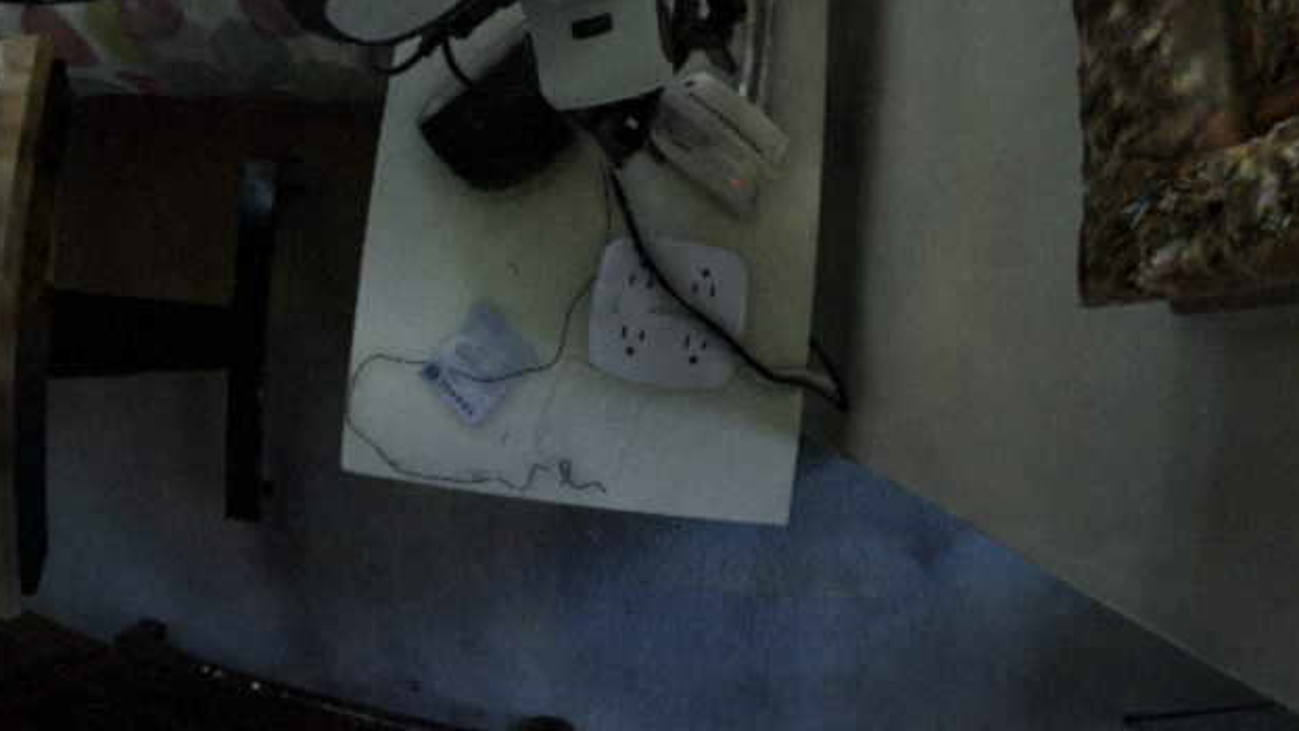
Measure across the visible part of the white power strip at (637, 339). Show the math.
Actual size ≈ 7.1 cm
Endpoints: (604, 371), (678, 302)
Apparent size = √((678 - 604)² + (371 - 302)²) = 101 px
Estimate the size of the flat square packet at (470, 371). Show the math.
Actual size ≈ 7.5 cm
Endpoints: (444, 398), (511, 331)
Apparent size = √((511 - 444)² + (398 - 331)²) = 95 px
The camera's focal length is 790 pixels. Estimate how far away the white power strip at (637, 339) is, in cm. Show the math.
Distance from the camera = focal length · actual size / apparent size = 790 · 7.1 / 101 = 55.5 cm
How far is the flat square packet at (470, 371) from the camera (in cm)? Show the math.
Distance from the camera = focal length · actual size / apparent size = 790 · 7.5 / 95 = 62.4 cm
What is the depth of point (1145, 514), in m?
0.188
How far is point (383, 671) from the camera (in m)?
1.271
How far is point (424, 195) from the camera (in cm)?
61.5
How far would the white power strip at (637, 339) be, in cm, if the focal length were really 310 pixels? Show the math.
Distance from the camera = focal length · actual size / apparent size = 310 · 7.1 / 101 = 21.8 cm
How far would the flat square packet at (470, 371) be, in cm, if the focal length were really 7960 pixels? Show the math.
Distance from the camera = focal length · actual size / apparent size = 7960 · 7.5 / 95 = 628.4 cm
